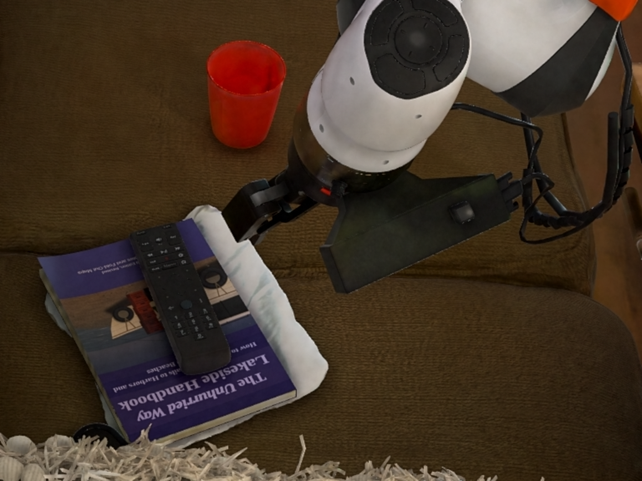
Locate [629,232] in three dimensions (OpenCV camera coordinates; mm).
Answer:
(398, -10, 2833)

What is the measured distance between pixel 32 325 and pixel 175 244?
0.150 meters

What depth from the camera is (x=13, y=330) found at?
1966mm

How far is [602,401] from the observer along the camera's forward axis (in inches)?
77.64

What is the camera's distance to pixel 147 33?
224.0 centimetres

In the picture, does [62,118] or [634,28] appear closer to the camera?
[62,118]

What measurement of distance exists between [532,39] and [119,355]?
61.4cm

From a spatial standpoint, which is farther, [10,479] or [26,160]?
[26,160]

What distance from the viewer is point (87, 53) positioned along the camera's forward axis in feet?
7.237

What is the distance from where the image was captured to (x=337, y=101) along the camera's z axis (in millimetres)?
1438

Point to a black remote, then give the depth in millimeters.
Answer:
(182, 284), 1965 millimeters

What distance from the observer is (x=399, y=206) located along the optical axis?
60.83 inches

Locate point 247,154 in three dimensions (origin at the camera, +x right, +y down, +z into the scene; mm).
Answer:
(-72, -84, 2135)

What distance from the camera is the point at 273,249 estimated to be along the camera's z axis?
207.0 centimetres

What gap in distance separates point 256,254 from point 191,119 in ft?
0.655

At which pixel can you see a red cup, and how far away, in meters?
(255, 68), 2.139 meters

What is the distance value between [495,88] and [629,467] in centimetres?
54.6

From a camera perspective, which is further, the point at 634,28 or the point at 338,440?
the point at 634,28

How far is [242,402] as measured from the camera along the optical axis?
1.898 m
